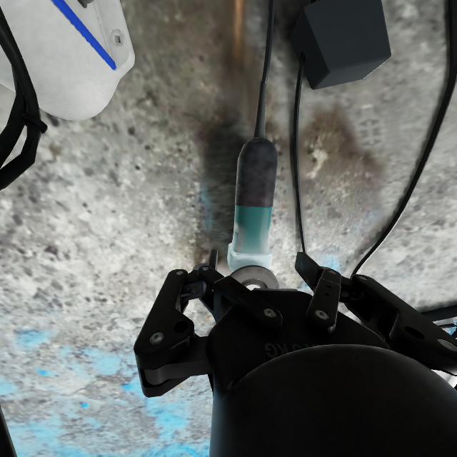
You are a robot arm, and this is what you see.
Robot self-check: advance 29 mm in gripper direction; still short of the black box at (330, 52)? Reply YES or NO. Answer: YES
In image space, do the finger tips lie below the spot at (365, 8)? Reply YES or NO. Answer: YES
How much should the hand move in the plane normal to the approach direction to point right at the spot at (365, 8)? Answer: right: 107 mm, up: 248 mm
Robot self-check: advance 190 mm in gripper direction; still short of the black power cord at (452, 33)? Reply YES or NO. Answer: NO
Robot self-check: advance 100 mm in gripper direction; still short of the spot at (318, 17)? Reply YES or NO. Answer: NO
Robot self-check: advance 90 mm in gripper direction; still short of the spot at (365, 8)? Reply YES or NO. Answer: NO
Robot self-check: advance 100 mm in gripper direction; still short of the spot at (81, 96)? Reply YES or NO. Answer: NO
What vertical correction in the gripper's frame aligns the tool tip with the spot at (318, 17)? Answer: up: 241 mm
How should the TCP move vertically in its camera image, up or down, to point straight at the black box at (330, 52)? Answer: up
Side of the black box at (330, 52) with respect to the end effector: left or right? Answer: right
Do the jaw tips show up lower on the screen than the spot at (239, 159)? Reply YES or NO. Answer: YES
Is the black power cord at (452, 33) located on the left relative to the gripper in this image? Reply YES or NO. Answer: NO
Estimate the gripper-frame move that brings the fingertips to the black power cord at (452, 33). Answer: right: 239 mm, up: 253 mm, forward: 76 mm
